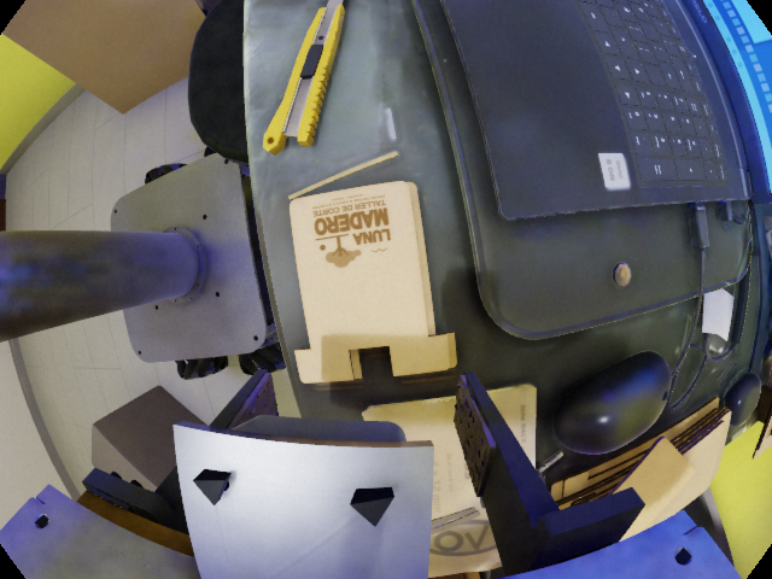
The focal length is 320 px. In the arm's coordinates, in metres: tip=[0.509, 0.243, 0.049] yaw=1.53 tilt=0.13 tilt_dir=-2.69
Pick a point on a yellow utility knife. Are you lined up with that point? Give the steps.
Yellow utility knife: at (287, 116)
Going straight down, the gripper lands at: (376, 357)
Gap right in the image ≈ -0.051 m
Gap up in the image ≈ 0.142 m
Image right, in the arm's axes = (cos(yaw), sin(yaw)) = (cos(1.53), sin(1.53)) = (0.041, 0.999)
Image up, in the arm's axes = (-sin(yaw), cos(yaw)) = (-0.999, 0.041)
Move = gap right × image right + gap up × image up = -0.051 × (0.041, 0.999) + 0.142 × (-0.999, 0.041) = (-0.144, -0.045) m
New position = tip + move = (0.509, 0.243) + (-0.144, -0.045) = (0.365, 0.198) m
Length of the move = √((-0.144)² + (-0.045)²) = 0.151 m
Lined up (within 0.02 m)? 0.151 ≥ 0.02, so no
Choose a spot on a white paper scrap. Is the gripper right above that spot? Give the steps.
White paper scrap: at (717, 316)
Going straight down, the gripper lands at: (376, 357)
Gap right in the image ≈ 0.260 m
Gap up in the image ≈ 0.024 m
Image right, in the arm's axes = (cos(yaw), sin(yaw)) = (cos(1.53), sin(1.53)) = (0.041, 0.999)
Image up, in the arm's axes = (-sin(yaw), cos(yaw)) = (-0.999, 0.041)
Move = gap right × image right + gap up × image up = 0.260 × (0.041, 0.999) + 0.024 × (-0.999, 0.041) = (-0.013, 0.261) m
New position = tip + move = (0.509, 0.243) + (-0.013, 0.261) = (0.496, 0.504) m
Length of the move = √((-0.013)² + 0.261²) = 0.261 m
Lined up (within 0.02 m)? 0.261 ≥ 0.02, so no
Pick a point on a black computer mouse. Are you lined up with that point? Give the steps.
Black computer mouse: at (647, 385)
Going straight down, the gripper lands at: (376, 357)
Gap right in the image ≈ 0.172 m
Gap up in the image ≈ -0.016 m
Image right, in the arm's axes = (cos(yaw), sin(yaw)) = (cos(1.53), sin(1.53)) = (0.041, 0.999)
Image up, in the arm's axes = (-sin(yaw), cos(yaw)) = (-0.999, 0.041)
Move = gap right × image right + gap up × image up = 0.172 × (0.041, 0.999) + (-0.016) × (-0.999, 0.041) = (0.023, 0.171) m
New position = tip + move = (0.509, 0.243) + (0.023, 0.171) = (0.532, 0.414) m
Length of the move = √(0.023² + 0.171²) = 0.173 m
Lined up (within 0.02 m)? 0.173 ≥ 0.02, so no
